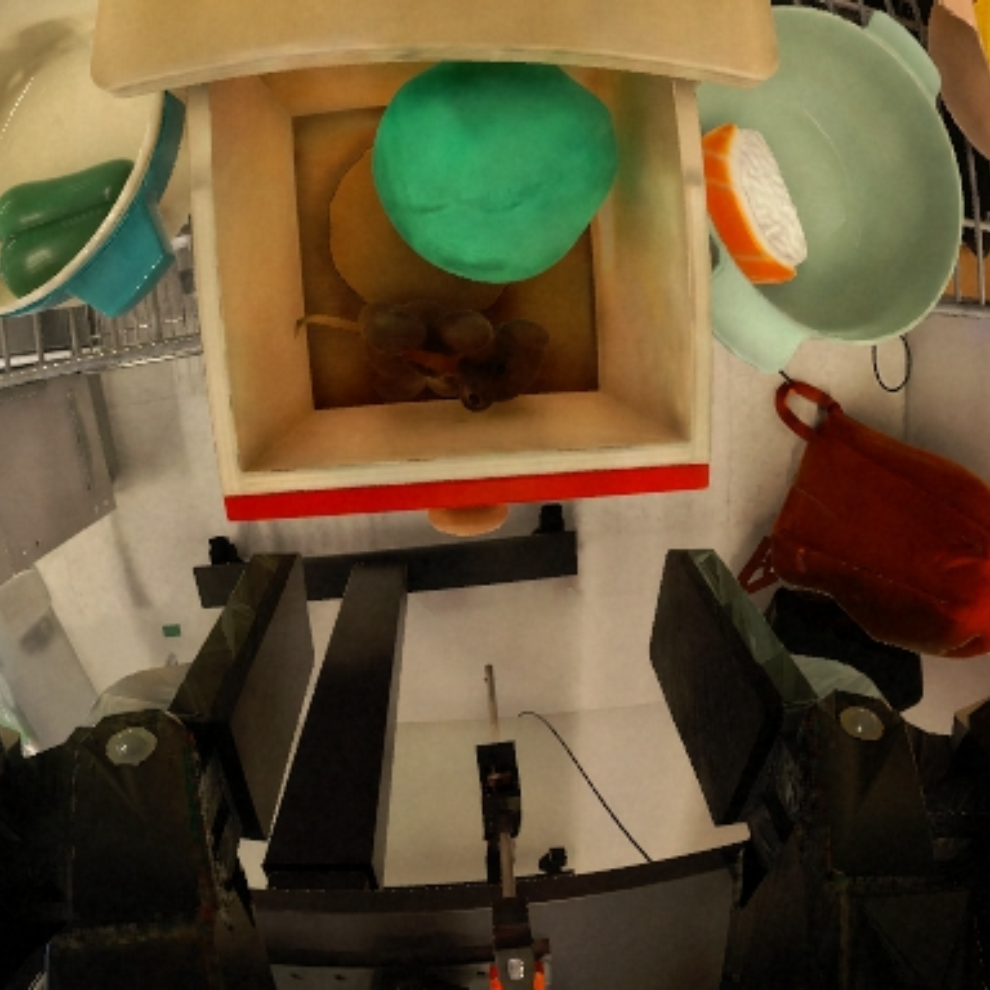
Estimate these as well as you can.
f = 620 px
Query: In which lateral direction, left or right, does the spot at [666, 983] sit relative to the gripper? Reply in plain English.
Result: Relative to the end effector, the spot at [666, 983] falls on the right.
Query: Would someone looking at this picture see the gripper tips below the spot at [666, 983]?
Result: No.
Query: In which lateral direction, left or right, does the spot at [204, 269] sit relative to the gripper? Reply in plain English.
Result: Relative to the end effector, the spot at [204, 269] falls on the left.
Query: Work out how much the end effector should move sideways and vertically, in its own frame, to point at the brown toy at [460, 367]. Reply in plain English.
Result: The alignment correction needed for the brown toy at [460, 367] in the end effector's frame is 2 mm left and 17 mm up.
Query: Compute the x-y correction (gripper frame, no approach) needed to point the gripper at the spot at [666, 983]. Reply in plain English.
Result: To line the gripper up with the spot at [666, 983] in its own frame, it should move 132 mm right and 344 mm down.
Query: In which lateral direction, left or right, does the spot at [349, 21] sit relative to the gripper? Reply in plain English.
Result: Relative to the end effector, the spot at [349, 21] falls on the left.
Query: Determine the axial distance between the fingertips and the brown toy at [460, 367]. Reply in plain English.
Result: Moving straight along its axis, the tool tip reaches the level of the brown toy at [460, 367] after 99 mm.
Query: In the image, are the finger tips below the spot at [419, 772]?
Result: No.
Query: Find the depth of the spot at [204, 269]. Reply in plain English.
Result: The camera is separated from the spot at [204, 269] by 120 mm.
